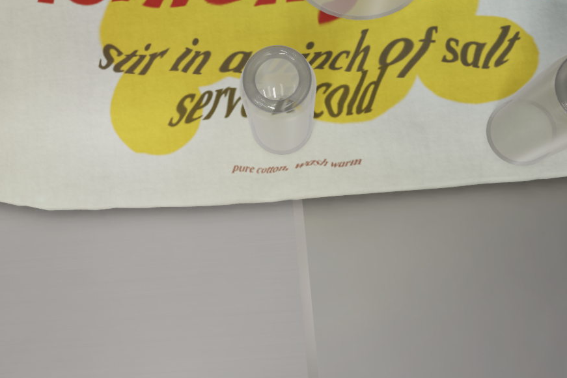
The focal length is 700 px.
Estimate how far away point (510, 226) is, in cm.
45.4
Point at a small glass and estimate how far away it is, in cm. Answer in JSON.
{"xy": [267, 81], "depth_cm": 34.9}
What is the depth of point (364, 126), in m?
0.46
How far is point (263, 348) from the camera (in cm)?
45.8
